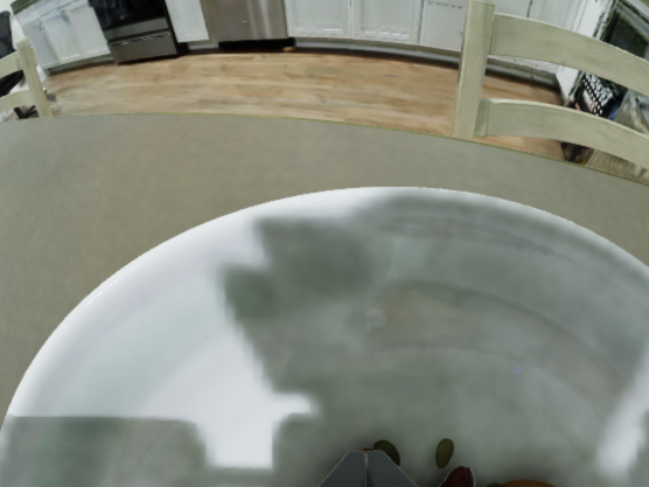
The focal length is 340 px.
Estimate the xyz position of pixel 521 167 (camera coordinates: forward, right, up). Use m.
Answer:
(0.155, 0.103, 0.040)

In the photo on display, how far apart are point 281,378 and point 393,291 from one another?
37mm

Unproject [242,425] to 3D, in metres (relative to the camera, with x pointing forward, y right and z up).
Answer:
(0.081, -0.023, -0.049)

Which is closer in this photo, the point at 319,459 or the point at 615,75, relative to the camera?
the point at 319,459

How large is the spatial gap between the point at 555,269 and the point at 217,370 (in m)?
0.078

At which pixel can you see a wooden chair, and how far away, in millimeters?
(572, 54), 261 millimeters

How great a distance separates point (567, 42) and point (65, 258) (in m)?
0.469

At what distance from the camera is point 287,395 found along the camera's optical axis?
84 millimetres

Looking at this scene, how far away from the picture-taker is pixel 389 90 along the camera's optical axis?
5.569ft

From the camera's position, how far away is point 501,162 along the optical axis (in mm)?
158

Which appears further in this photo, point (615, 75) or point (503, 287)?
point (615, 75)

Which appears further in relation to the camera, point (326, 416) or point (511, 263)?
point (326, 416)

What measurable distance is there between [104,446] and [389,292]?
7.7cm

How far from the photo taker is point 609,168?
85.6 cm

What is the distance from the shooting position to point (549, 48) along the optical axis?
261 millimetres

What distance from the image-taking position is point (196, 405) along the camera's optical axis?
2.96 inches

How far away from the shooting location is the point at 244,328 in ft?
0.240

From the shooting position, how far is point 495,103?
30.6 centimetres
